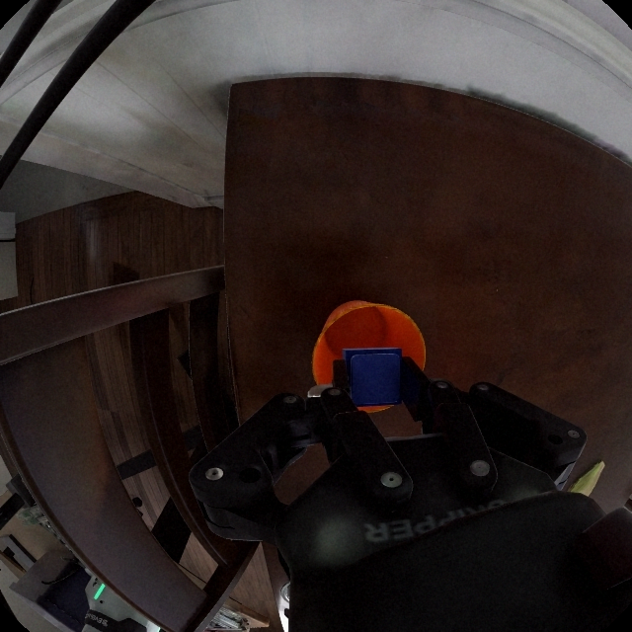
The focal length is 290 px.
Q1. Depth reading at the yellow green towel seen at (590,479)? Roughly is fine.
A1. 32 cm.

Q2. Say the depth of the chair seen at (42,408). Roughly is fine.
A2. 13 cm.

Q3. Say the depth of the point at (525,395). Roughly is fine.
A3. Maybe 29 cm.

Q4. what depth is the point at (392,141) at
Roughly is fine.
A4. Depth: 23 cm.

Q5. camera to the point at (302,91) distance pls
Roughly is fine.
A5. It's about 22 cm away.

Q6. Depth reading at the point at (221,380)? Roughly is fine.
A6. Close to 110 cm.

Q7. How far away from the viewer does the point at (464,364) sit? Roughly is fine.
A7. The depth is 28 cm.

